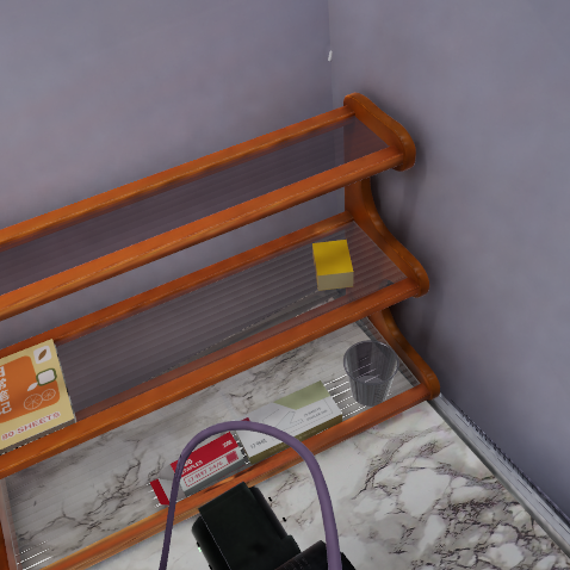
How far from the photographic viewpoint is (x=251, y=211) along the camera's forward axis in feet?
1.732

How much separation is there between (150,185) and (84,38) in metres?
0.131

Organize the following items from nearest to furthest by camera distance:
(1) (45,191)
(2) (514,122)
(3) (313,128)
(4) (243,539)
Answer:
(4) (243,539) → (2) (514,122) → (1) (45,191) → (3) (313,128)

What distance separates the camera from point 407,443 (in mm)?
685

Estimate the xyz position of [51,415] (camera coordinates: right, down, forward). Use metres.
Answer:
(-0.211, 0.118, 0.555)

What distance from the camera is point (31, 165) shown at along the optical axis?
0.542 metres

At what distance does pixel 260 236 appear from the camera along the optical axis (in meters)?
0.752

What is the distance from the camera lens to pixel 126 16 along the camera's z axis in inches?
20.06

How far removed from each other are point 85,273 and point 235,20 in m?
0.264

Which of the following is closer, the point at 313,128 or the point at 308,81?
the point at 313,128

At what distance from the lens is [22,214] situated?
566 mm

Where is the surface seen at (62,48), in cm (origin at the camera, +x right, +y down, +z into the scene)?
(-17.7, -18.9, 49.7)

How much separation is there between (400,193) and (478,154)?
0.452 feet

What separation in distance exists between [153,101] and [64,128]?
0.083 meters

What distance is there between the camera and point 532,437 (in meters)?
0.648

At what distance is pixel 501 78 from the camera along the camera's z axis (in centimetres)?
46.1

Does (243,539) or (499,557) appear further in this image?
(499,557)
